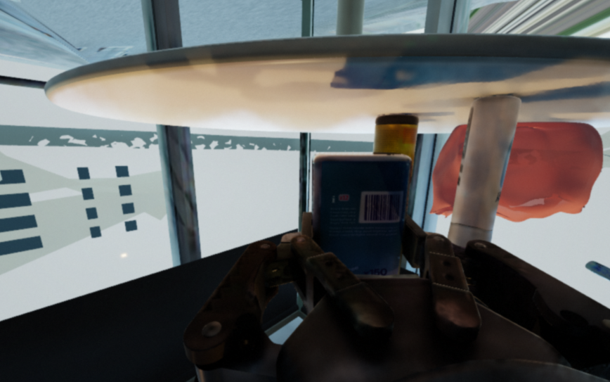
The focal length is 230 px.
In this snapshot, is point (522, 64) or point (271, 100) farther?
point (271, 100)

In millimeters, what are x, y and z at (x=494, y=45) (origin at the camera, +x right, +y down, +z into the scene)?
(71, -54, 85)

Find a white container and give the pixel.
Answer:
(494, 145)

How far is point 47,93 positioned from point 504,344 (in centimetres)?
32.3

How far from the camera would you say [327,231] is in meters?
0.133

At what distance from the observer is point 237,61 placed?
0.335ft

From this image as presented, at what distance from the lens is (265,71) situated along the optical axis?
0.110m

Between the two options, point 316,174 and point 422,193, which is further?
point 422,193

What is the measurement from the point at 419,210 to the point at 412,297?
1.360 metres

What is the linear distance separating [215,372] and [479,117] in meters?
0.198

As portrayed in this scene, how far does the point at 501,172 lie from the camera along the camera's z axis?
6.19 inches

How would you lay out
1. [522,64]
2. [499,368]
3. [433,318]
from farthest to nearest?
1. [522,64]
2. [433,318]
3. [499,368]

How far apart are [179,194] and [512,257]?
145.6 centimetres

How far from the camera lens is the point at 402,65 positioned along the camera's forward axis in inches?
3.76

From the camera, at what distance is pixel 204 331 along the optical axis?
67mm

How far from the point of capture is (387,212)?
0.427 ft

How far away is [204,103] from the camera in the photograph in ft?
0.701

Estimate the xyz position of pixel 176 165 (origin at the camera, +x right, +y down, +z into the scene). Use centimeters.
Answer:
(-70.6, -13.7, 129.4)
